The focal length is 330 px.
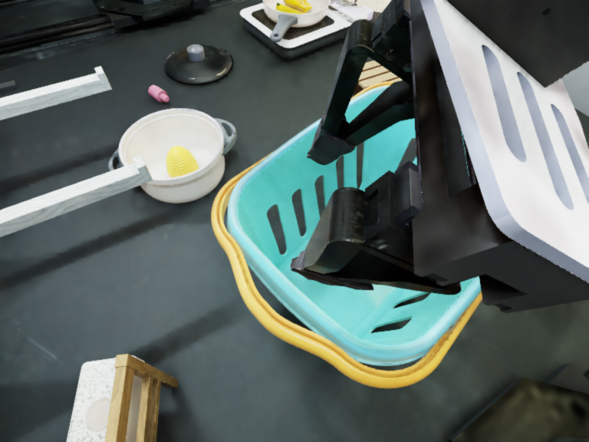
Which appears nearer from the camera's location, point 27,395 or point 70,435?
point 70,435

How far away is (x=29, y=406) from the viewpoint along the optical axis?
0.28 metres

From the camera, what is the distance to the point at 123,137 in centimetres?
37.8

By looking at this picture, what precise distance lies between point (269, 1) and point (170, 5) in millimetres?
183

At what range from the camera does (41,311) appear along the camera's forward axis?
1.049 ft

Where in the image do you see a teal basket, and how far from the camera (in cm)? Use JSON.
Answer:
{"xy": [447, 315], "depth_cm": 20.0}

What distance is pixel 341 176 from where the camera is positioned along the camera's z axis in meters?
0.43

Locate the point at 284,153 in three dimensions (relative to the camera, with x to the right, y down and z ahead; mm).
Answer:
(-8, -57, 275)

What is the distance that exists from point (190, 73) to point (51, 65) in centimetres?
23.9

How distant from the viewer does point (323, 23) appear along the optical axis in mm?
578

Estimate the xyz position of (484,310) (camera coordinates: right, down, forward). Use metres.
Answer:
(0.195, 0.092, 0.334)

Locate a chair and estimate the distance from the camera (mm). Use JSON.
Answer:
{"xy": [151, 406], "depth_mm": 234}

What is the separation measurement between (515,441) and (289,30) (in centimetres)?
61.3

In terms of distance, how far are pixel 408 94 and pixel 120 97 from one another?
18.98 inches

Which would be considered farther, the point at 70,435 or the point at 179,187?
the point at 179,187

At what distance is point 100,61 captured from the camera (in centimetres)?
55.1

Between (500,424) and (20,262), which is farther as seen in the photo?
(20,262)

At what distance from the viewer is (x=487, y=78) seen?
73 mm

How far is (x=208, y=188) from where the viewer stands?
391 millimetres
